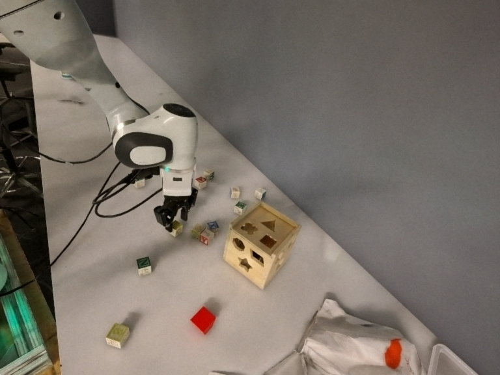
less depth (the letter block at 122,334 vs the wooden shape sorter cube at 263,215)	The letter block.
the letter block at 122,334 - width	4.0 centimetres.
estimated width of the red block at 200,320	4.6 centimetres.
